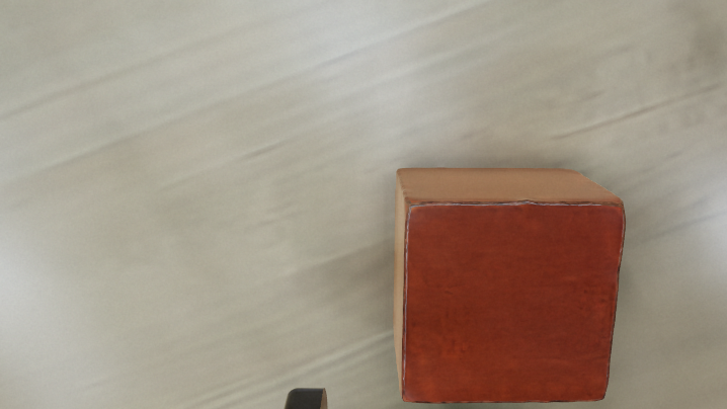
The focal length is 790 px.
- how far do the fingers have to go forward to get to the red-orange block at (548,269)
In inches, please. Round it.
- ~1in
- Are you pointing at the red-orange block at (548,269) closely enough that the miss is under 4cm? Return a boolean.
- true
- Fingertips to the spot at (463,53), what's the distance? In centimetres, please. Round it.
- ~10cm
